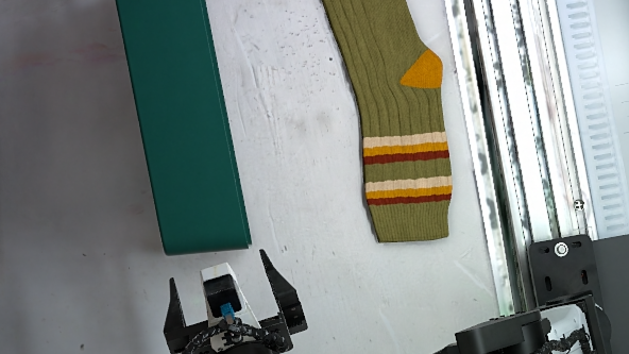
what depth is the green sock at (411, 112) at Around 4.43 metres
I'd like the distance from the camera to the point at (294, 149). Around 4.43 metres
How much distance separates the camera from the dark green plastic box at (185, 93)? Around 4.19 metres
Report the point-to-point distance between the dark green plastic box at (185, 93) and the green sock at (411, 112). Around 0.34 metres
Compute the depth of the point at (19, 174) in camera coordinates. Around 4.41 metres
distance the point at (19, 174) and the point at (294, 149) Around 0.29 metres
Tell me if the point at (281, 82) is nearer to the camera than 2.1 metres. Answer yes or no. No
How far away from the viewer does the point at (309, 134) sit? Around 4.43 metres
